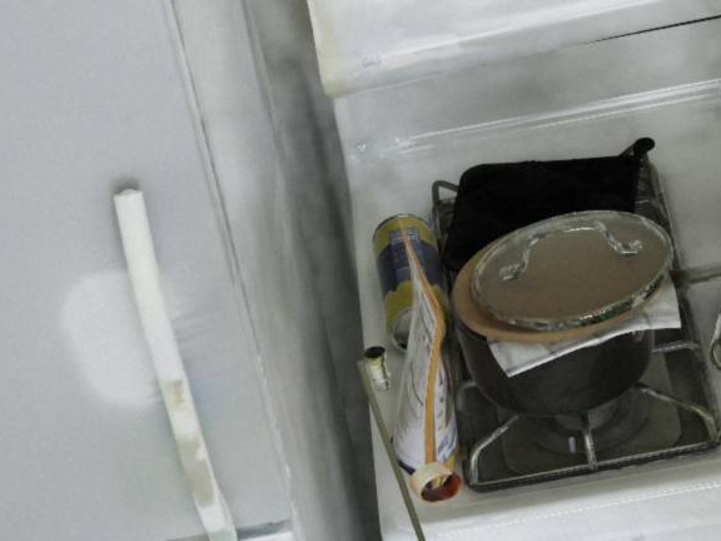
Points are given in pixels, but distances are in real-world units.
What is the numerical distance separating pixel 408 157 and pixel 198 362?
712 millimetres

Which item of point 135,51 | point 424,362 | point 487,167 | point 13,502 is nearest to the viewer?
point 135,51

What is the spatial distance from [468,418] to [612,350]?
17.6 centimetres

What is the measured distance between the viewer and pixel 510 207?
2.695m

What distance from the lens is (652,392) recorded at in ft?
8.024

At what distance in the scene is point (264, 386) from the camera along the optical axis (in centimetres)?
223.0

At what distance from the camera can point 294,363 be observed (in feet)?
8.461

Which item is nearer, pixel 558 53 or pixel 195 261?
pixel 195 261

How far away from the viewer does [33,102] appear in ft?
6.656

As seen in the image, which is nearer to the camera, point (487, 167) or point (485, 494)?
point (485, 494)

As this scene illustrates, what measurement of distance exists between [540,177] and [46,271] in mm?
733

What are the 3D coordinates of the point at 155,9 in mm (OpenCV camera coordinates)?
(-139, -177, 1992)

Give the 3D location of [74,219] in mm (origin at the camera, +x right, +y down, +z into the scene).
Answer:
(-204, -36, 2088)

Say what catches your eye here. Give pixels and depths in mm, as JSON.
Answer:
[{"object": "glass lid", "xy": [576, 271], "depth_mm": 2399}, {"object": "white cloth", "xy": [650, 318], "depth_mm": 2374}, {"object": "food pouch", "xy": [426, 420], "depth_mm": 2399}, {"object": "grate", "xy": [717, 433], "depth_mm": 2423}]

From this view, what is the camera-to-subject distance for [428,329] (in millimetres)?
2371

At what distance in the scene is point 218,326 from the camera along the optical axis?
7.054 ft

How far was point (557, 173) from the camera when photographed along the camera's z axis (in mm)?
2727

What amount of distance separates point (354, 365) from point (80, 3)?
1.296 m
